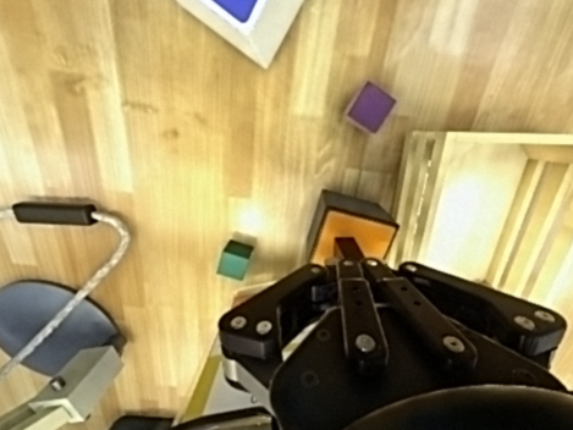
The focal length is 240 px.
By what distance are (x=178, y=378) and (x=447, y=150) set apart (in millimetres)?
379

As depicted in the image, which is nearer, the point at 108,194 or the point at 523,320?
the point at 523,320

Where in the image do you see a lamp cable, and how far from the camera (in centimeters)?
[50, 209], 21.6 centimeters

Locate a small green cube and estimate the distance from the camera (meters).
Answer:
(232, 253), 0.211 meters

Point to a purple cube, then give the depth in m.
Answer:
(370, 106), 0.164 m

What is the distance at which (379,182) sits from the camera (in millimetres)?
207

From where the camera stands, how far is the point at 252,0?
4.40 inches

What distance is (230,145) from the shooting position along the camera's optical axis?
0.204m

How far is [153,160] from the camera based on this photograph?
0.212 meters

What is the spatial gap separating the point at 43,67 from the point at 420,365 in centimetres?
30.2

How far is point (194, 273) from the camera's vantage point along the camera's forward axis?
0.250 meters

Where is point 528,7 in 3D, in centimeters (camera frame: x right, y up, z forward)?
(16.9, 14.4, 16.1)

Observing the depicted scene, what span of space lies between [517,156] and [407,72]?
0.118 metres

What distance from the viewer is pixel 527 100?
0.588ft

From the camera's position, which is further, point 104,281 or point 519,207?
point 104,281

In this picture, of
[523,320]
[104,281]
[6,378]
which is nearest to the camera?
[523,320]

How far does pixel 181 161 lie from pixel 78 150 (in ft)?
0.287

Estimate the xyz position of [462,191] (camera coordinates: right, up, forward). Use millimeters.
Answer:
(155, 21, 202)

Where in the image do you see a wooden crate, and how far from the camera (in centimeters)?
[457, 204], 20.7 centimeters

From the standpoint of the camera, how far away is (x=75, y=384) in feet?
0.703

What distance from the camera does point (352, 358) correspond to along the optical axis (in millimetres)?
66
